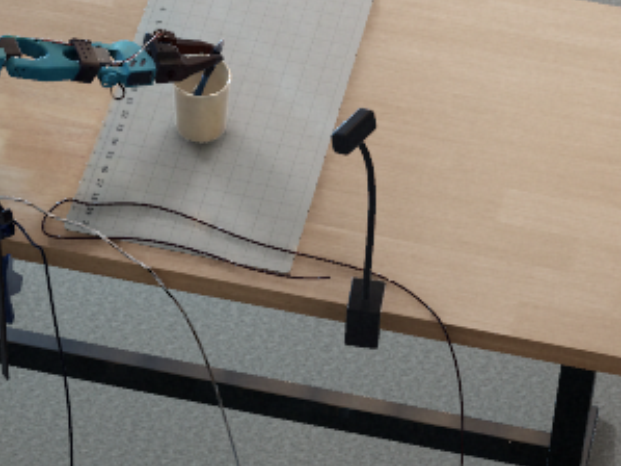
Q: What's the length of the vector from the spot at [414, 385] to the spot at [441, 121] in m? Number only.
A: 0.92
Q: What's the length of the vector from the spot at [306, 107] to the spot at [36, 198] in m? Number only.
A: 0.40
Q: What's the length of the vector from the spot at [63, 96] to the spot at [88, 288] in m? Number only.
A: 0.98
